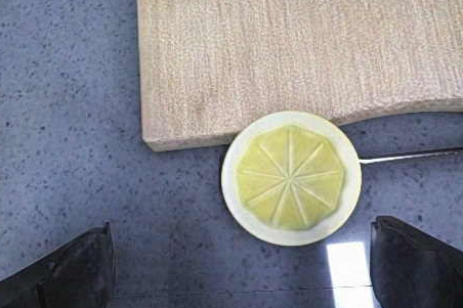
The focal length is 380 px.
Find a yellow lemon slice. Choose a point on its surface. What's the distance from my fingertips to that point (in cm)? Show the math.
Where the fingertips would meet: pixel (239, 245), depth ≈ 11.8 cm
Yellow lemon slice: pixel (320, 183), depth ≈ 15.8 cm
Ahead = object depth - fingertip depth = 15.8 - 11.8 = 4.0 cm
Right of the fingertips ≈ 3.6 cm
Down from the fingertips ≈ -1.8 cm
Straight-line distance = sqrt(ahead^2 + right^2 + down^2) = sqrt(4.0^2 + 3.6^2 + (-1.8)^2) = 5.7 cm
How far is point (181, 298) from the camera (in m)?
0.165
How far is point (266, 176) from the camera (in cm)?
16.0
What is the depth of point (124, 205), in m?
0.179
